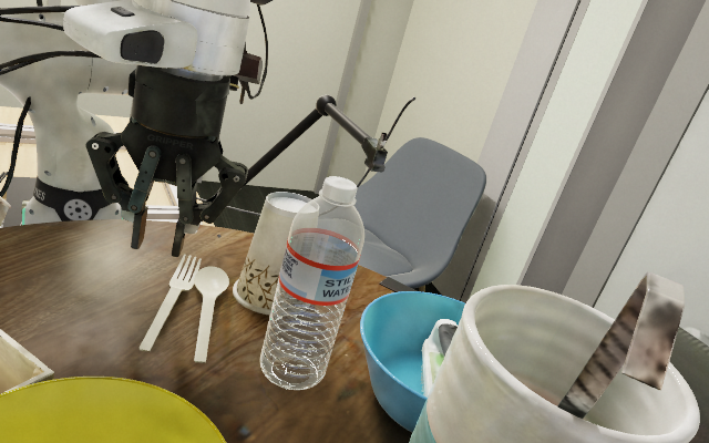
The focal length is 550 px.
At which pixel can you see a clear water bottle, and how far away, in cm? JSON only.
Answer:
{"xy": [309, 319], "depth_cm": 45.9}

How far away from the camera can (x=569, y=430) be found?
25.4 cm

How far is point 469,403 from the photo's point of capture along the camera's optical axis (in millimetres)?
290

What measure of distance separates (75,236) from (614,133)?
6.208 ft

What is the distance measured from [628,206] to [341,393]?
1.71 m

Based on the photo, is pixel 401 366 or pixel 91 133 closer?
pixel 401 366

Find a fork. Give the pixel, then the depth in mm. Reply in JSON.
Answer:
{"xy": [157, 322], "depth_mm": 525}

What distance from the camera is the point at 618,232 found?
194.0cm

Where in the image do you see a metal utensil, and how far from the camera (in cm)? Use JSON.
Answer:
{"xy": [641, 318], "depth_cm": 18.6}

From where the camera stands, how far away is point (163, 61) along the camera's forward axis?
15.80 inches

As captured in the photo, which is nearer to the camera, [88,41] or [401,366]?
[88,41]

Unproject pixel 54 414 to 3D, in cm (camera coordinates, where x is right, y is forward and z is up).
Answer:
(-19.3, 35.5, -12.5)

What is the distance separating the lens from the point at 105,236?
648mm

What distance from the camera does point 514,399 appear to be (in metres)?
0.27

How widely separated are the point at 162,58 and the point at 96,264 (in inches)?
11.43

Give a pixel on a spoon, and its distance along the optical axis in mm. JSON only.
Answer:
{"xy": [208, 284], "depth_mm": 610}

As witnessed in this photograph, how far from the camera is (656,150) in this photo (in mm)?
1831

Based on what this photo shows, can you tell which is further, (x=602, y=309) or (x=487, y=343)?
(x=602, y=309)

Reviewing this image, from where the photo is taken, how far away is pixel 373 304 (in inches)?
21.18

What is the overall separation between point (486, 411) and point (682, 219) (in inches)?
69.42

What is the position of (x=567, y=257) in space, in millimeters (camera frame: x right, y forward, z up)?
(836, 2154, -141)
